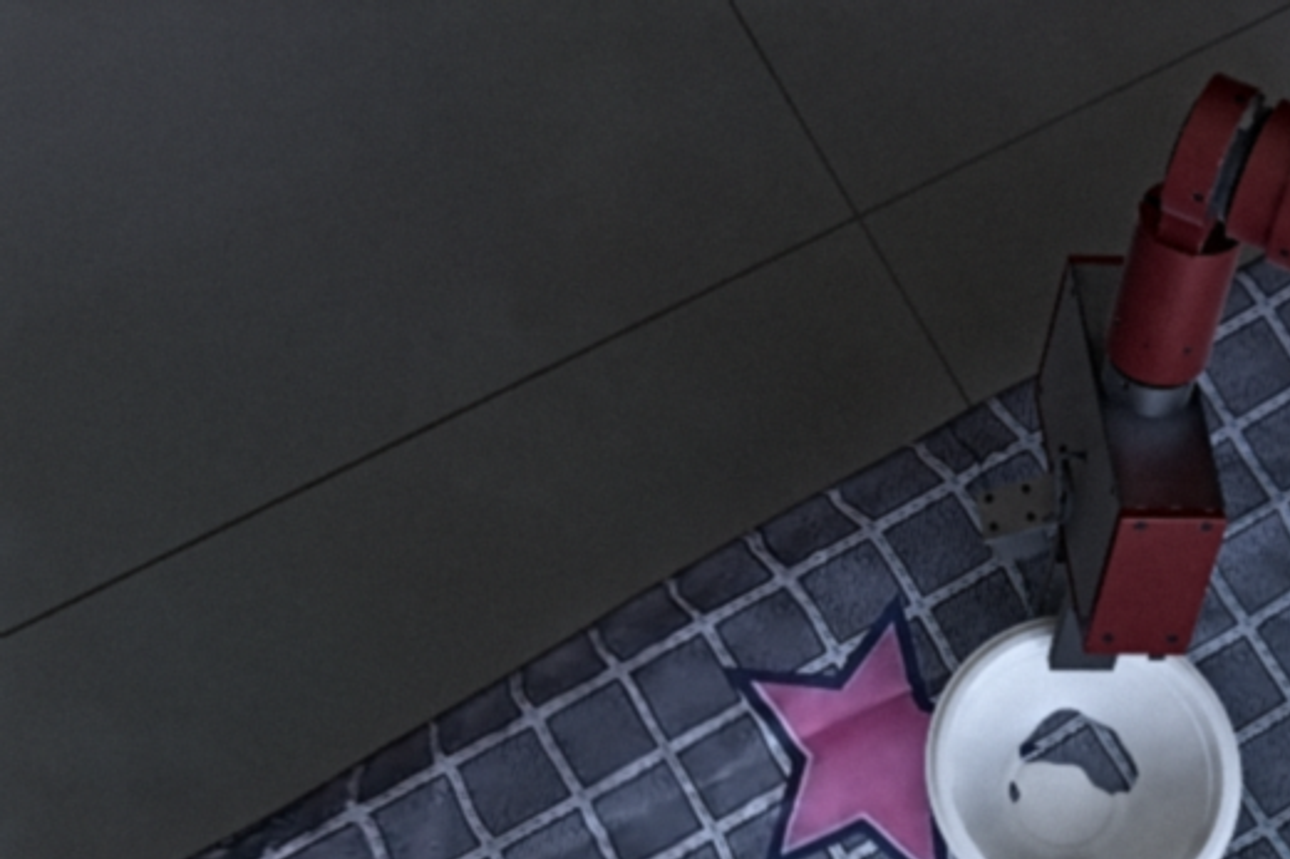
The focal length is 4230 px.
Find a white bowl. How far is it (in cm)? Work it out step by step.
Position in the image: (1000, 693)
Opposite edges: (928, 730), (1235, 828)
Apparent size = √((1235 − 928)² + (828 − 730)²) = 322 px
Actual size ≈ 13.9 cm
Depth = focal length × actual size ÷ apparent size = 4230 × 13.9 ÷ 322 = 182.6 cm
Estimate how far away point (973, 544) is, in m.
1.87
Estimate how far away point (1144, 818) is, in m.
1.85
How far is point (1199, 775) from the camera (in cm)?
183.6
